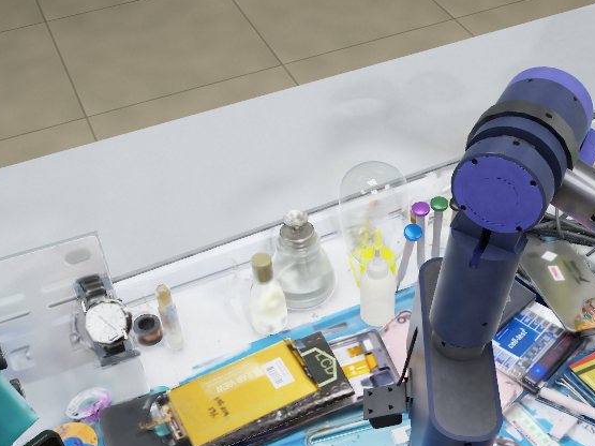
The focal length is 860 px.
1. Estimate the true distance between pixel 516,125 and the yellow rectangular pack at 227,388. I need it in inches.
17.4 inches
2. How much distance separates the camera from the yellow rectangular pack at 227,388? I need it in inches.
32.3 inches
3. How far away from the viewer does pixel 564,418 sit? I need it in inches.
31.3 inches
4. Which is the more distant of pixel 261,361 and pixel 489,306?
Pixel 261,361
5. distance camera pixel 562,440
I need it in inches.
30.8 inches
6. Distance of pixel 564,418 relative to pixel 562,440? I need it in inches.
0.9 inches
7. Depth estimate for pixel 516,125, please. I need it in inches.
19.0 inches
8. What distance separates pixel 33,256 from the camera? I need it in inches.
32.0 inches
